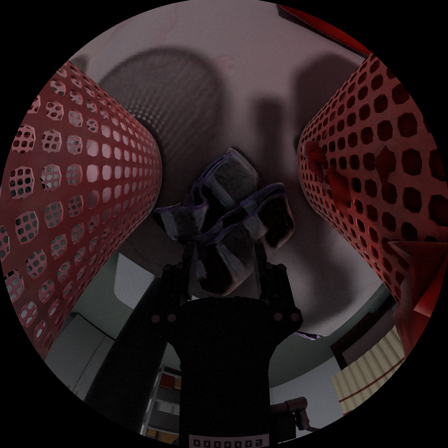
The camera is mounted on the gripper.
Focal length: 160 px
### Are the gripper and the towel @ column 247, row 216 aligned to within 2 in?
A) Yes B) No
A

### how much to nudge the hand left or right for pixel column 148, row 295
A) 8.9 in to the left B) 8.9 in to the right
A

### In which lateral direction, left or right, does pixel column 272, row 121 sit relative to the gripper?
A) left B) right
B

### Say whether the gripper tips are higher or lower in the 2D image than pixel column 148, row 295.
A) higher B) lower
A

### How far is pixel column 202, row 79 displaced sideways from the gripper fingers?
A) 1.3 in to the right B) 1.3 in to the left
B

